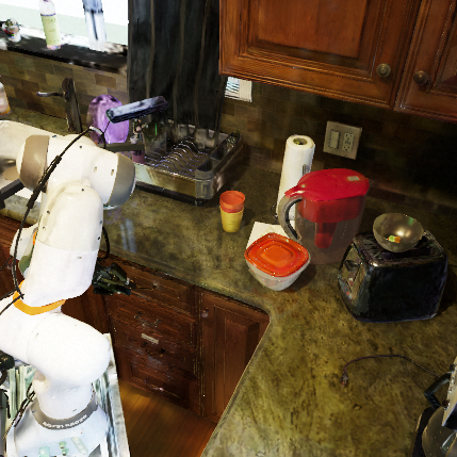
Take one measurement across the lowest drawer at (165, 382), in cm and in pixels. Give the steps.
Real size ≈ 36.7 cm
Edges: (117, 361), (199, 397)
Size in the image = √((199 - 117)² + (397 - 361)²) = 90 px
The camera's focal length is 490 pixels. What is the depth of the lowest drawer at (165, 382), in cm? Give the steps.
Depth = focal length · real size / size in the image = 490 · 36.7 / 90 = 199.8 cm
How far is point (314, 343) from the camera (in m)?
1.264
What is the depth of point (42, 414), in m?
1.032
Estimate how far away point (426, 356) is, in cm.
124.1
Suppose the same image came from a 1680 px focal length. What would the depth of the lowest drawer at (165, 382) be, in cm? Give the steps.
Depth = focal length · real size / size in the image = 1680 · 36.7 / 90 = 685.1 cm
